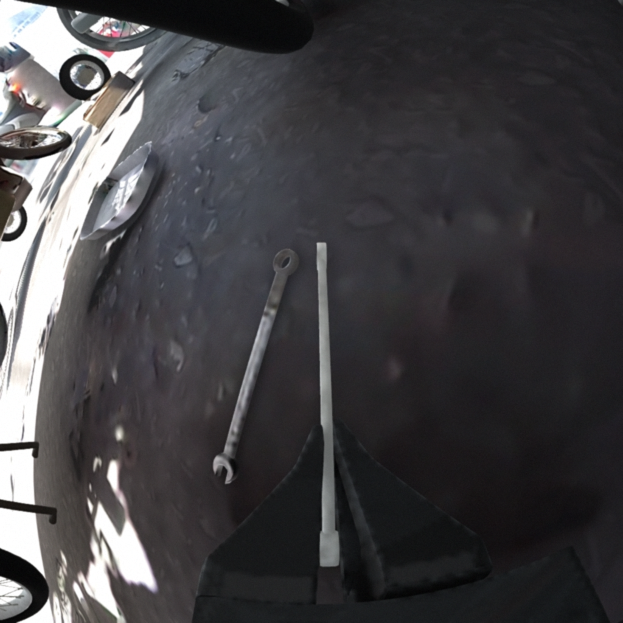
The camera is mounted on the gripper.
Prompt: dist the long off-white bar at pixel x=331, y=541 to point x=186, y=33? Reply in plain English.
Response: The 3D distance between the long off-white bar at pixel x=331, y=541 and point x=186, y=33 comes to 29.6 cm.

Prompt: The spanner at pixel x=228, y=460 vs the tray at pixel x=112, y=213, which is nearer the lens? Reply in plain English.
Response: Weighing the spanner at pixel x=228, y=460 against the tray at pixel x=112, y=213 for camera distance, the nearer is the spanner.

Prompt: Can you tell if point x=158, y=25 is closer to the camera than the long off-white bar at pixel x=331, y=541?
Response: No.

Prompt: Find the depth of point x=332, y=533. Reply in plain English.
Response: Looking through the camera, point x=332, y=533 is about 8.4 cm away.

